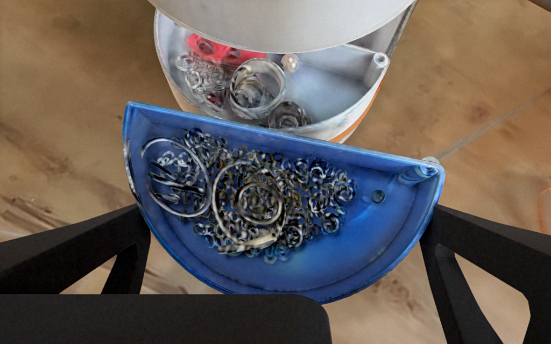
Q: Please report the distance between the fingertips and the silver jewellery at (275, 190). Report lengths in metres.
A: 0.010m
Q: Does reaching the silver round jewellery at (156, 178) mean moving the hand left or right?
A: Left
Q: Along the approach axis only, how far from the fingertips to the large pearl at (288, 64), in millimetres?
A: 79mm
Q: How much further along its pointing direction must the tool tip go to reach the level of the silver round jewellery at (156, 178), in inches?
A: 0.5in
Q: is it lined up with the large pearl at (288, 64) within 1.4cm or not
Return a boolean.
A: False
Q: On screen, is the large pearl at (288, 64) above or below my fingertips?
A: Above
